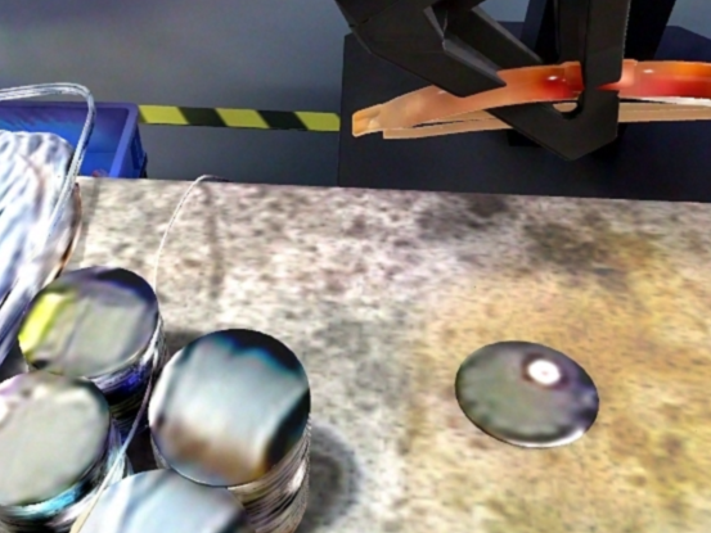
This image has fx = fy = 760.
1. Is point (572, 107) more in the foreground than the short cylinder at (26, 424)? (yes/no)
No.
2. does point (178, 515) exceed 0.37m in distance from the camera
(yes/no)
No.
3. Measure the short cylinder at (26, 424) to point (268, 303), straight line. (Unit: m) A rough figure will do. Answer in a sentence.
My estimate is 0.09m.
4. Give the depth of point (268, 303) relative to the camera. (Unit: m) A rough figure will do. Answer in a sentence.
It's roughly 0.25m from the lens.
